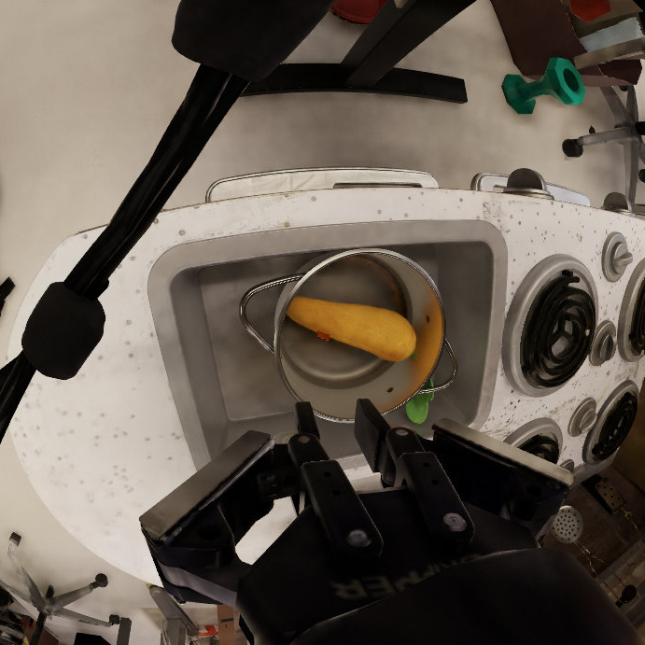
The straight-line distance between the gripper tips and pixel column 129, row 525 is 9.0 in.
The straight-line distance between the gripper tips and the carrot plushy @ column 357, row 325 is 4.0 in.
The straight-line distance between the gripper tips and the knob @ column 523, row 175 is 11.6 in.
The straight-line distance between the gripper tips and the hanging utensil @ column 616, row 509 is 16.4 in.
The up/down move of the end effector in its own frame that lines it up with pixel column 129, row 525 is 5.7 in down.
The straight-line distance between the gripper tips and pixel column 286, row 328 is 4.9 in.
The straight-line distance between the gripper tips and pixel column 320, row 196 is 4.9 in.
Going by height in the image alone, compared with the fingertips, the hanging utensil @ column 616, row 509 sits lower.
